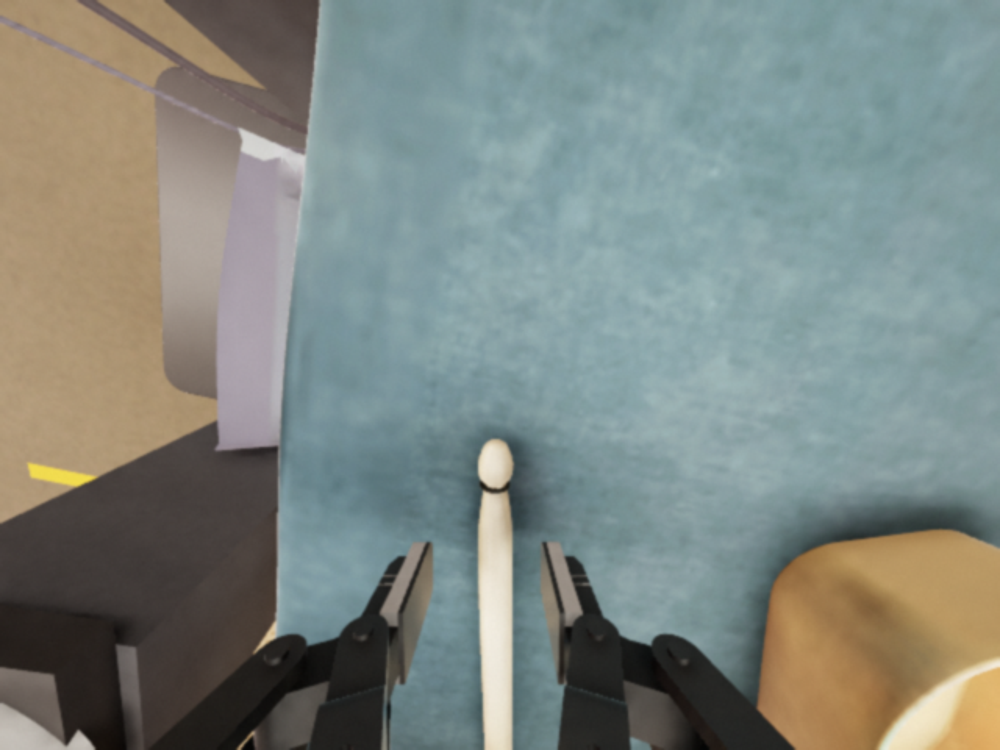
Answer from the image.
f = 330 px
gap between jaw tips and the wooden drumstick at (496, 544)?
About 1.1cm.
Need the left-right offset of the spot at (175, 585) wrt the fingertips.
For the spot at (175, 585): 19.4cm to the left.
Looking at this wrist-camera photo, should the end effector go up or down to be pointed right at the spot at (411, 721)?
Go down to aim at the spot at (411, 721).
Is the spot at (175, 585) higher or lower than the gripper's aim point in the wrist camera, and by what distance?
Roughly 6.0cm down.
